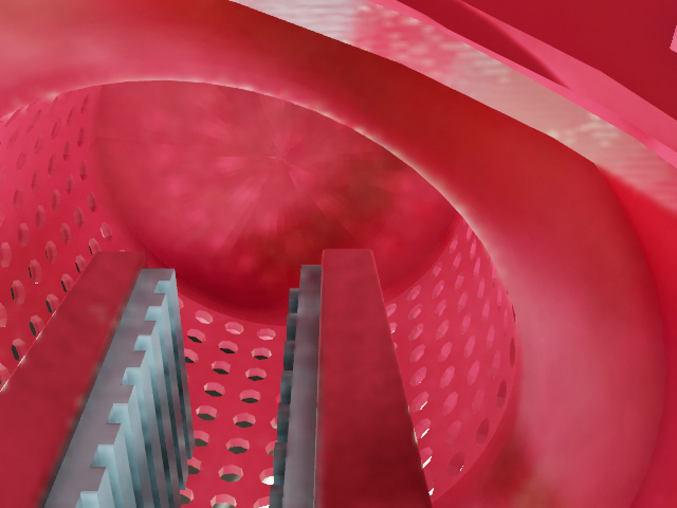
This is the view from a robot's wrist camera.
**Question:** What's the straight distance from the point at (474,351) over to the point at (110,350)?
A: 29.3 cm
B: 8.3 cm
C: 15.6 cm
D: 4.4 cm
**Answer:** D

**Question:** what is distance of the point at (474,351) to the camera
A: 5.0 cm
B: 9.3 cm
**Answer:** B

**Question:** I need to know which is nearer the camera, the point at (110,350) or the point at (250,355).
A: the point at (250,355)
B: the point at (110,350)
**Answer:** B

**Question:** Tell me if the point at (232,415) is nearer to the camera than 5 cm.
A: No
B: Yes
**Answer:** A

**Question:** What's the depth to the point at (399,237)?
A: 12.3 cm
B: 7.5 cm
C: 20.0 cm
**Answer:** A

**Question:** Roughly how far is the point at (486,489) from the point at (250,355) in the actual scene?
A: 11.8 cm
B: 5.2 cm
C: 7.9 cm
D: 3.5 cm
**Answer:** B

**Question:** Is the point at (486,489) in excess of 4 cm from the lens?
A: No
B: Yes
**Answer:** B

